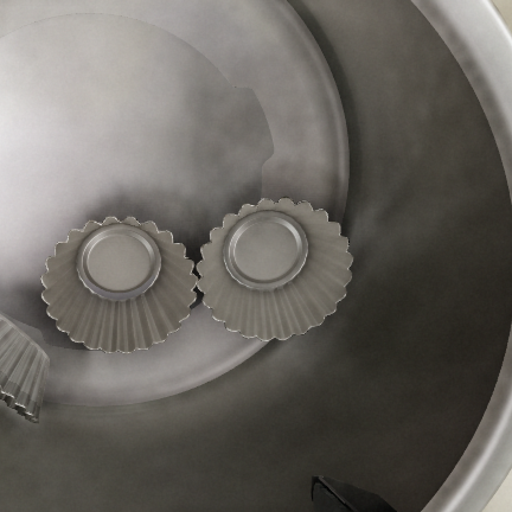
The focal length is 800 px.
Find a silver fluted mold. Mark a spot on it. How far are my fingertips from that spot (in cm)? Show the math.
Where the fingertips would meet: pixel (145, 484), depth ≈ 17.1 cm
Silver fluted mold: pixel (249, 268), depth ≈ 29.3 cm
Ahead = object depth - fingertip depth = 29.3 - 17.1 = 12.2 cm
Right of the fingertips ≈ 3.9 cm
Down from the fingertips ≈ -4.4 cm
Straight-line distance = √(ahead² + right² + down²) = √(12.2² + 3.9² + (-4.4)²) = 13.5 cm
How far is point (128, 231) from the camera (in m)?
0.285
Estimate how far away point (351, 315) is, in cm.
26.9
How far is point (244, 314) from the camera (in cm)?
28.8
